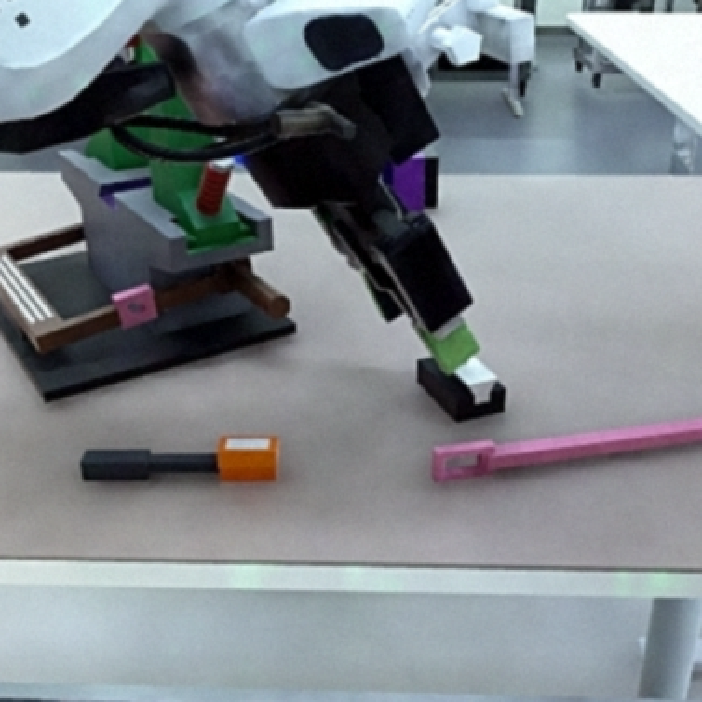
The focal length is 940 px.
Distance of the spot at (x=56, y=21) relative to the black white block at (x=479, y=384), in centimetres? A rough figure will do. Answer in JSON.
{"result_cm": 30}

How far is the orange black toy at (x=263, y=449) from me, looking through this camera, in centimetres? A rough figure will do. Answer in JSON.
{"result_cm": 48}

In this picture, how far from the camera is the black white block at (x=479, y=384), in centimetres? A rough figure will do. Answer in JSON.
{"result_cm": 53}

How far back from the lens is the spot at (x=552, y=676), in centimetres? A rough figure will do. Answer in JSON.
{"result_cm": 154}

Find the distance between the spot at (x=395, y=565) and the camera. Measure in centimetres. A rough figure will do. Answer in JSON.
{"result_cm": 43}

